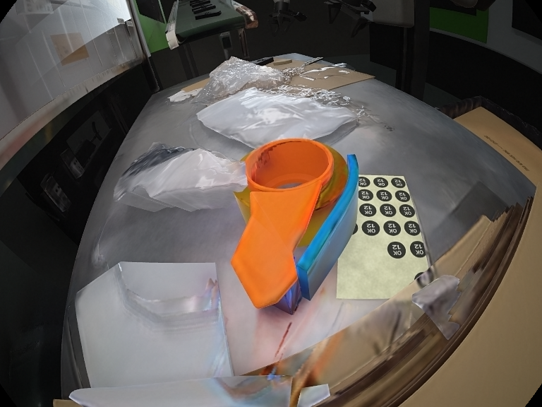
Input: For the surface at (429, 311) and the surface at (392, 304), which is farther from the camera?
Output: The surface at (392, 304)
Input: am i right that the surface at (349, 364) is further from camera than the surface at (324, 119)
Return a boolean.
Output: False
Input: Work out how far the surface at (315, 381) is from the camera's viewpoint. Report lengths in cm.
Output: 12.0 centimetres
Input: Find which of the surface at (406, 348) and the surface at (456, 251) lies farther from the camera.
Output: The surface at (456, 251)
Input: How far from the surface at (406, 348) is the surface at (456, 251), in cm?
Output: 11.5 centimetres
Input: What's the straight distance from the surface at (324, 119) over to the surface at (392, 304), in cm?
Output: 27.6 centimetres
